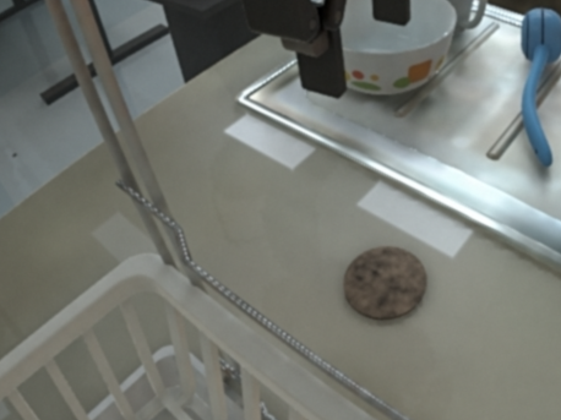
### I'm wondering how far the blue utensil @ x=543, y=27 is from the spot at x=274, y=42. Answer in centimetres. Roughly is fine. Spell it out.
thirty centimetres

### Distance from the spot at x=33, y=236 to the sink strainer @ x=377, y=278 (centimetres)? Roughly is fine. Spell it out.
thirty centimetres

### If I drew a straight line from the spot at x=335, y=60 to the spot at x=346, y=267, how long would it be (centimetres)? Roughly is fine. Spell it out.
eighteen centimetres

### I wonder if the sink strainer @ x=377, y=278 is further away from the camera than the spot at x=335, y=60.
yes

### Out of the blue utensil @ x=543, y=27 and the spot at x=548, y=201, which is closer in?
the spot at x=548, y=201

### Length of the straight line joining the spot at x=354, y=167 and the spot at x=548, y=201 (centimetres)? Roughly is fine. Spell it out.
sixteen centimetres

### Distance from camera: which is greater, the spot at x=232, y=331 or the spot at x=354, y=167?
the spot at x=354, y=167

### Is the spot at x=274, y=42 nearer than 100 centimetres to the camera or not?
yes

